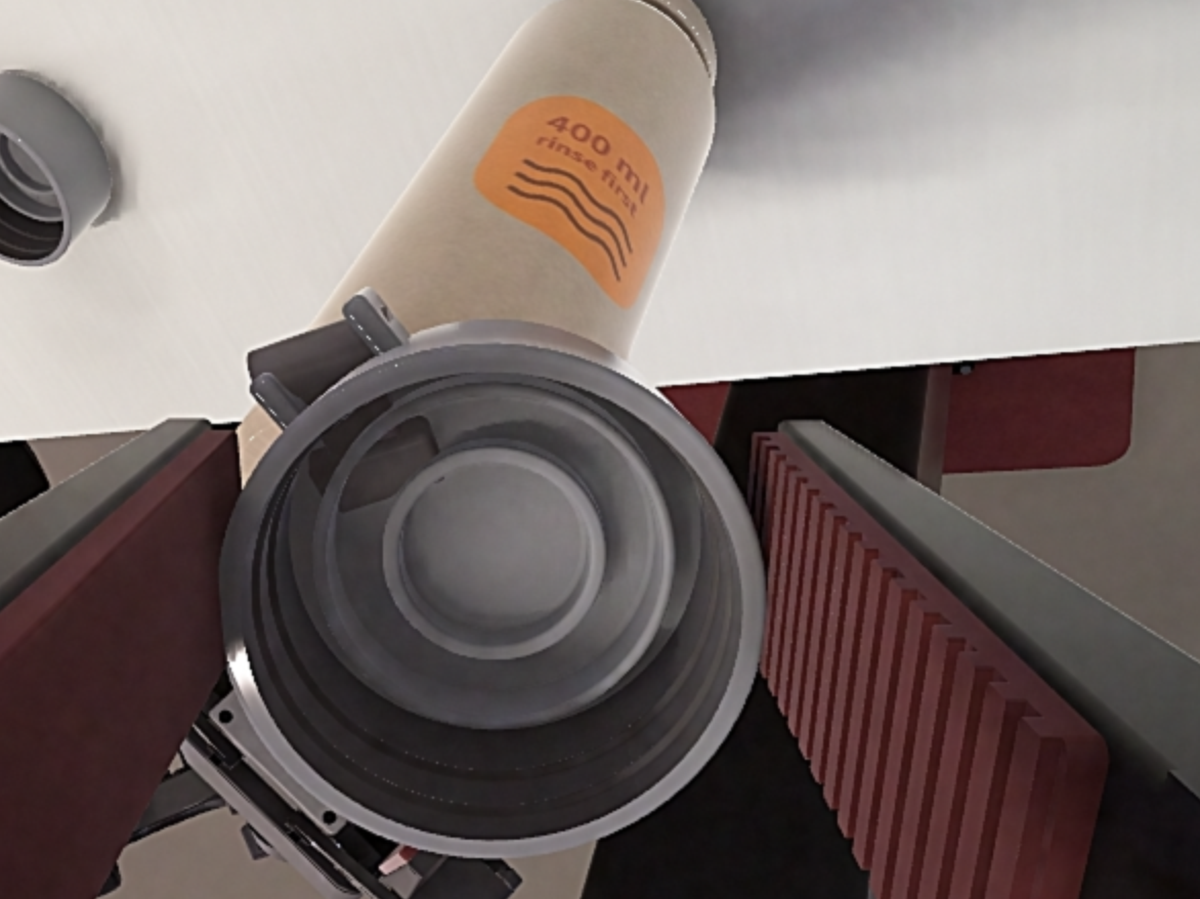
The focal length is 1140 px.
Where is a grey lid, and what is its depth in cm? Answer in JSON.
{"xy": [435, 678], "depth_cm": 14.2}
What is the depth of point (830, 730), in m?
0.09
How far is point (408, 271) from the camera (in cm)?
19.3
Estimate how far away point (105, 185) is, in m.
0.38
